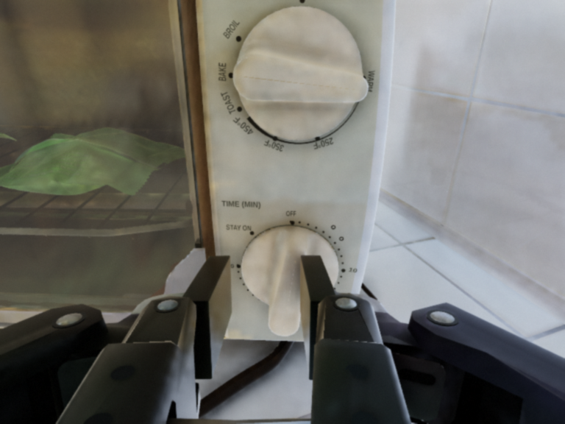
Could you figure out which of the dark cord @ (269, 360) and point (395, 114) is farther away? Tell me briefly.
Farther: point (395, 114)
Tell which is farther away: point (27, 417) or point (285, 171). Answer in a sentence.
Point (285, 171), it's more distant.
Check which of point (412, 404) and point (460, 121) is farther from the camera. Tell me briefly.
Probably point (460, 121).
